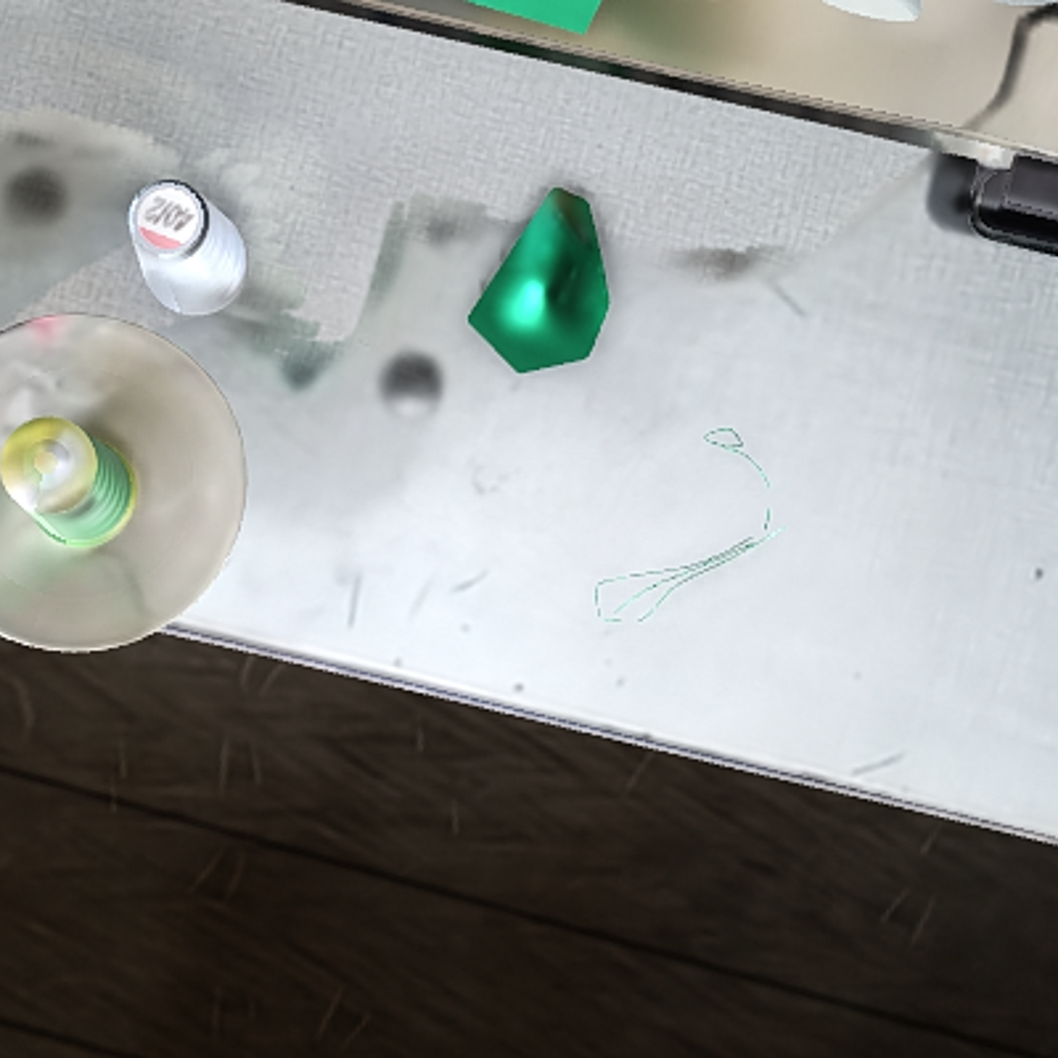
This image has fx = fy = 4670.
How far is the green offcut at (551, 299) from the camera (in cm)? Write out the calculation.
Actual size ≈ 6.1 cm
Opposite edges: (508, 364), (596, 233)
Size in pixels = √((596 - 508)² + (364 - 233)²) = 158 px
Distance = focal length × actual size / size in pixels = 4670 × 6.1 / 158 = 180.3 cm
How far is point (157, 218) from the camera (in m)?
1.712
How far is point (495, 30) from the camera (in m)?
1.825
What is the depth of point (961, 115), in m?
1.810
